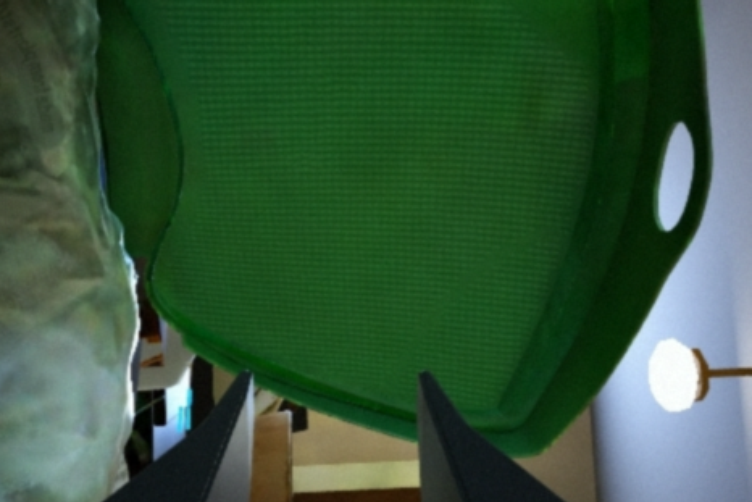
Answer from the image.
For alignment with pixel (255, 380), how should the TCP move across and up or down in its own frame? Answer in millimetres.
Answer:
Move 36 mm to the left and 73 mm down.
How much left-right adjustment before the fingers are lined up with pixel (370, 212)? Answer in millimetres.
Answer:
Approximately 13 mm to the right.
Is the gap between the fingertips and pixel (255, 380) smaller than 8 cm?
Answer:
no
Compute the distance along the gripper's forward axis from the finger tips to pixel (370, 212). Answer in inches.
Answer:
Estimated 6.5 in.
